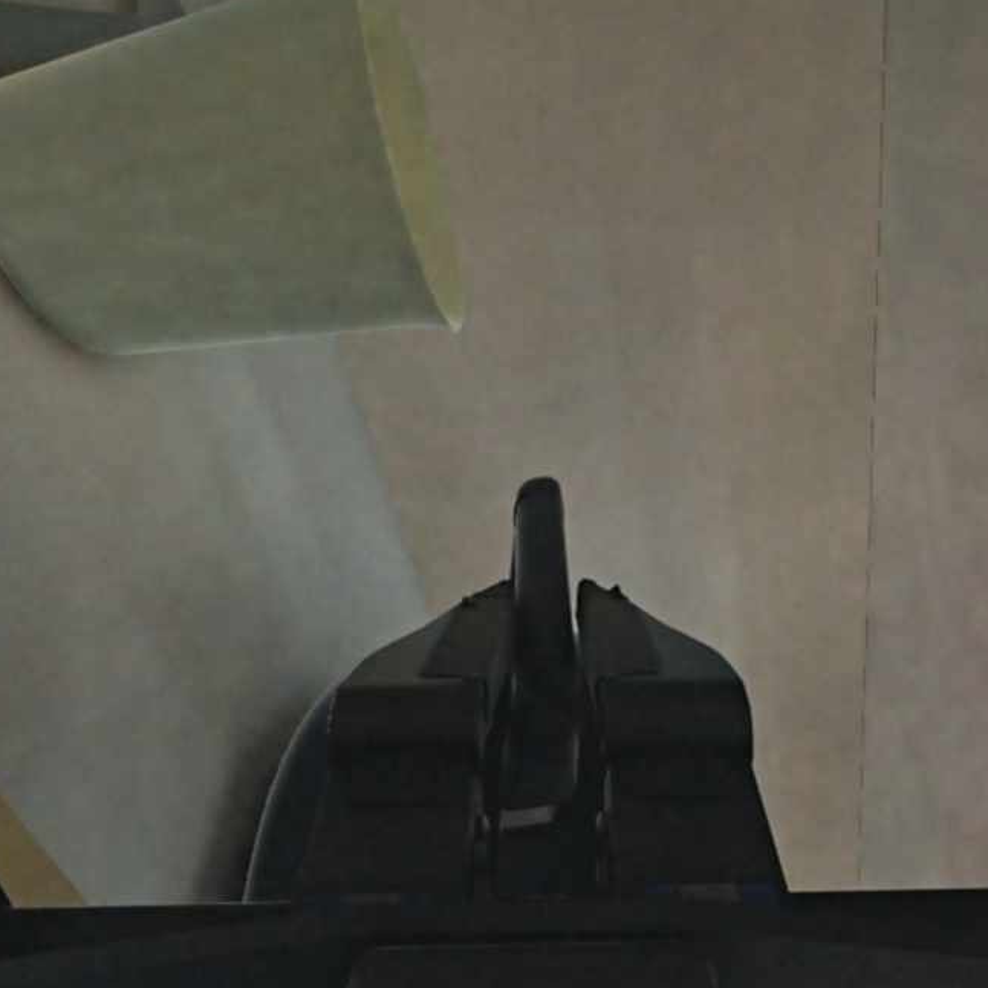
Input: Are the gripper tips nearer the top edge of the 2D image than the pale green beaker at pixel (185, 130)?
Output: no
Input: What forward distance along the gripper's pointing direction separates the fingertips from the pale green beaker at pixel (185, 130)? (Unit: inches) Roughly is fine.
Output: 1
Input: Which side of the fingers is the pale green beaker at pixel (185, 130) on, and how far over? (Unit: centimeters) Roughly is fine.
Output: left by 7
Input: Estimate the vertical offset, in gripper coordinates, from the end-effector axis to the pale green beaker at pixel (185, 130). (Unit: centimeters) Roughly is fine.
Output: up by 9
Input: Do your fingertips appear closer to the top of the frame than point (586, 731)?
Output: yes
